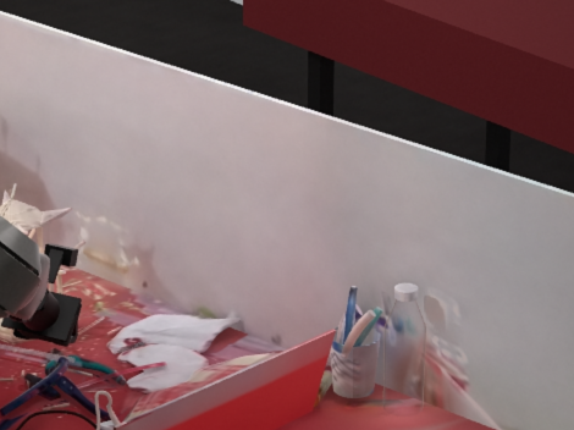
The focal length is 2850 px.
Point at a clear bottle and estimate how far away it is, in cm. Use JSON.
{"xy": [397, 335], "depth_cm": 407.4}
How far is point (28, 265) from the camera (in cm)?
345.8
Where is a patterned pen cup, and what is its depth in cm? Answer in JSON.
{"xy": [358, 375], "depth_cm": 416.4}
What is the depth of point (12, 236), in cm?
344.1
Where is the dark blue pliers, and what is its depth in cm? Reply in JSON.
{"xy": [61, 380], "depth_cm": 420.7}
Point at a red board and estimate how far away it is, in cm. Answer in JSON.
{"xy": [271, 403], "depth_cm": 406.3}
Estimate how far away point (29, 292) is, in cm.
346.5
